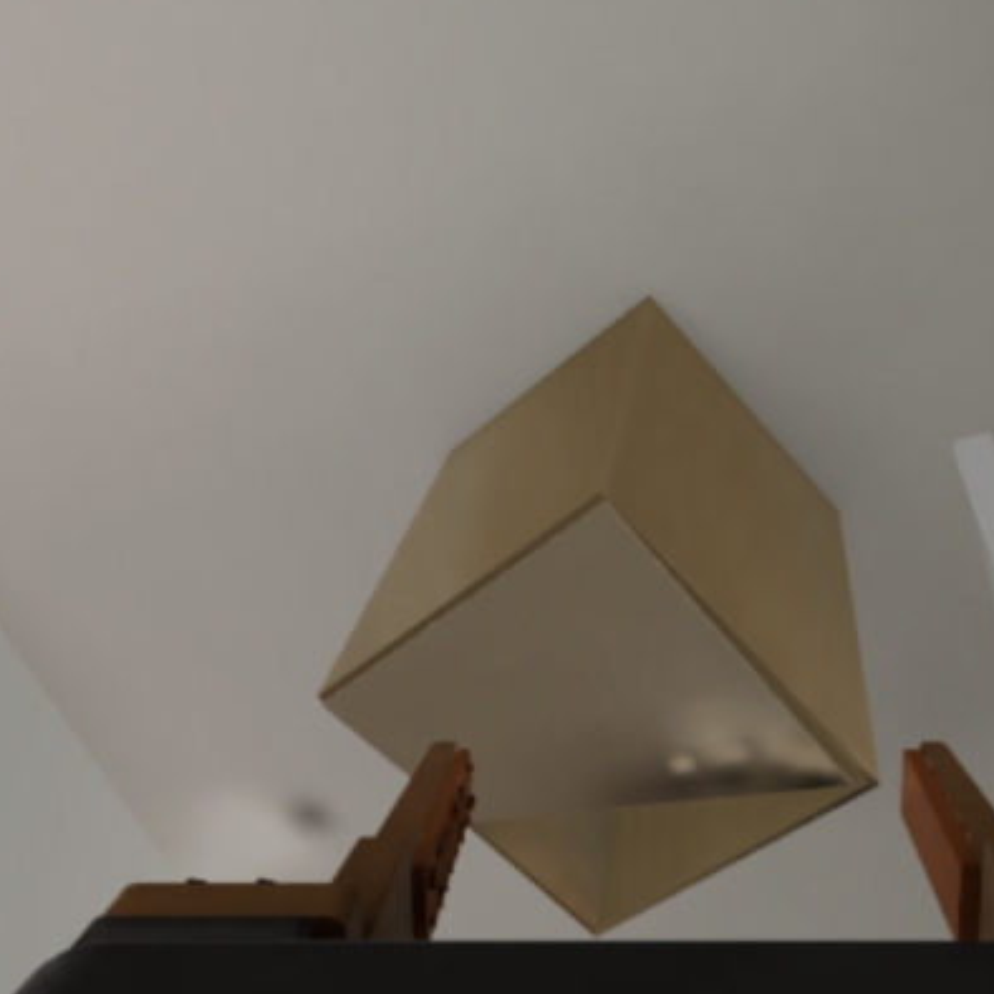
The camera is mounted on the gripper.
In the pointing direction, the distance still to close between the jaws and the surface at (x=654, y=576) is 17.1 inches.
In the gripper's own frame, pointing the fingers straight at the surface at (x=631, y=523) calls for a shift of 0.8 inches left and 2.9 inches down.
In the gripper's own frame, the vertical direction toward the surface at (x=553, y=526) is down.
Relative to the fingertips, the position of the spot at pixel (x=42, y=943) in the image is lower.
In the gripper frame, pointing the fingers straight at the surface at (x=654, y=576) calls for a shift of 0.2 inches left and 4.1 inches down.
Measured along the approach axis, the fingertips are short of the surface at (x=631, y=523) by 17.0 inches.
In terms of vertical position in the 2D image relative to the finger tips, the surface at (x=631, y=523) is further up.
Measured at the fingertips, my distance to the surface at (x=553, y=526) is 17.6 inches.
